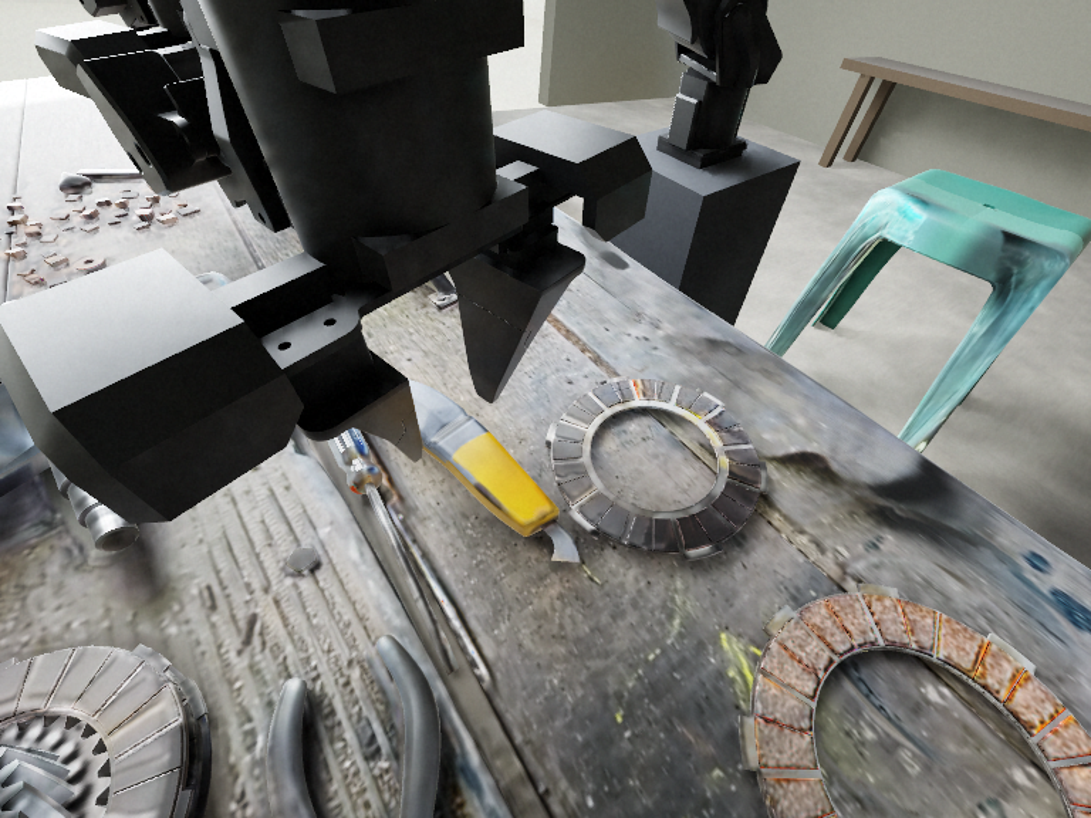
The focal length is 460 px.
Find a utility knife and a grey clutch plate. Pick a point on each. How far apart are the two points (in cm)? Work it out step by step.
Utility knife: pixel (466, 455), depth: about 20.1 cm
Grey clutch plate: pixel (715, 524), depth: about 19.2 cm
Offset in the image plane: about 10.8 cm
Depth offset = 20.1 - 19.2 = 0.9 cm
Distance = sqrt(offset in the image plane^2 + depth offset^2) = sqrt(10.8^2 + 0.9^2) = 10.8 cm
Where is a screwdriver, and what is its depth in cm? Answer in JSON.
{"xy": [361, 480], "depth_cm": 19.6}
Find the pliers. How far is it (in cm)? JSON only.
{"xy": [414, 712], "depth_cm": 14.1}
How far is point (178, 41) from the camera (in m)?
0.299
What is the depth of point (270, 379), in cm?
9.6
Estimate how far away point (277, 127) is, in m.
0.095
